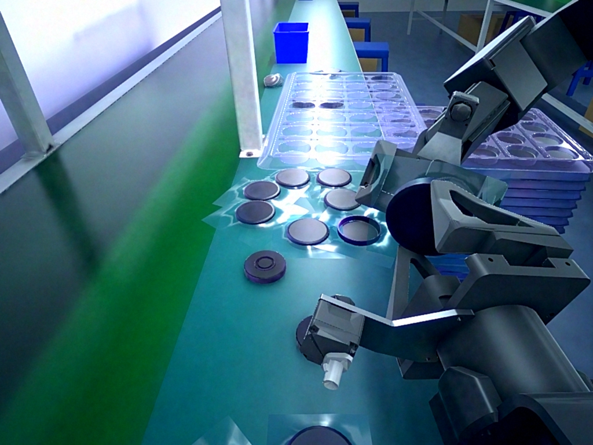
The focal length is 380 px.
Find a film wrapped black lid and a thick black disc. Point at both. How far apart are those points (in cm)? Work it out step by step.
Film wrapped black lid: pixel (358, 242), depth ≈ 53.9 cm
Thick black disc: pixel (261, 264), depth ≈ 50.0 cm
Offset in the image plane ≈ 13.5 cm
Depth offset = 53.9 − 50.0 = 3.9 cm
Straight-line distance = √(offset in the image plane² + depth offset²) = √(13.5² + 3.9²) = 14.1 cm
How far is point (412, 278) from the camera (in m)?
0.492
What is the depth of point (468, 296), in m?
0.187
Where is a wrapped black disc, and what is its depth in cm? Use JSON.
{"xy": [241, 225], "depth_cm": 58.0}
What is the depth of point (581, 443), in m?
0.139
